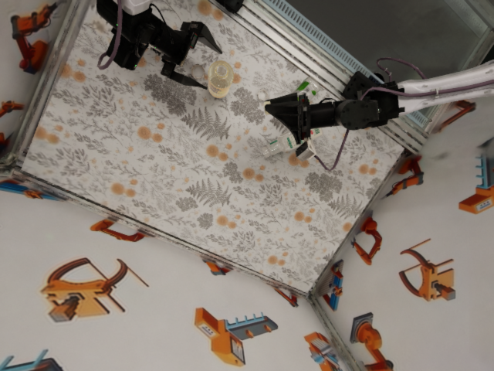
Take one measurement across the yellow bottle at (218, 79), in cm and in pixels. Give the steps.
Physical span ≈ 6.1 cm
Endpoints: (208, 79), (233, 79)
Apparent span = 233 − 208 = 25 px
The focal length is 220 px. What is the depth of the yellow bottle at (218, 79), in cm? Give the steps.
Distance = focal length × physical span ÷ apparent span = 220 × 6.1 ÷ 25 = 53.7 cm
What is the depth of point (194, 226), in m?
0.796
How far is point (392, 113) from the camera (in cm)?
47.9
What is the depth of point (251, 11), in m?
0.675
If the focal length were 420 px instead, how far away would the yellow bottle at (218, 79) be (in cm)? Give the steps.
Distance = focal length × physical span ÷ apparent span = 420 × 6.1 ÷ 25 = 102.5 cm
